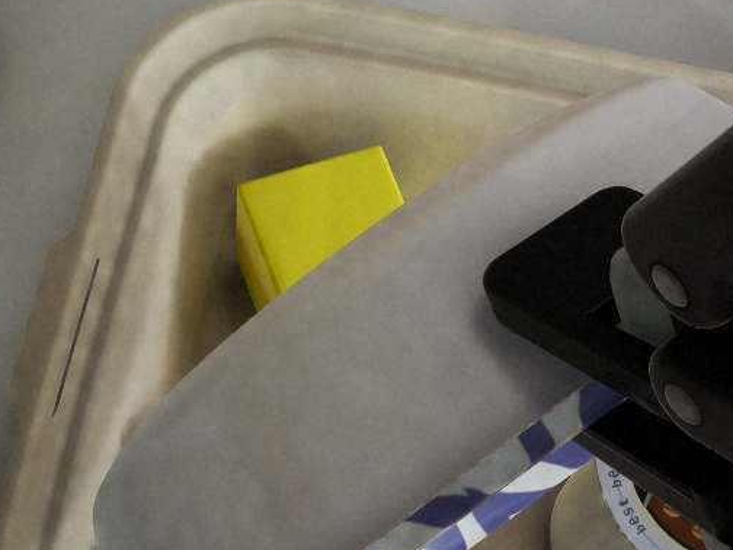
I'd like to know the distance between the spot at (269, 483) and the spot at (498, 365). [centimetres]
Around 3.1 centimetres.
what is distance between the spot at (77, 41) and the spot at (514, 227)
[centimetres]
Around 25.6 centimetres.
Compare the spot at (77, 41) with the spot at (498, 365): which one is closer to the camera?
The spot at (498, 365).
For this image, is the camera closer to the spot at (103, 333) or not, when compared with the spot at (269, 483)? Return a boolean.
False
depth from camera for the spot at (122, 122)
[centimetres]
Around 47.2 centimetres.
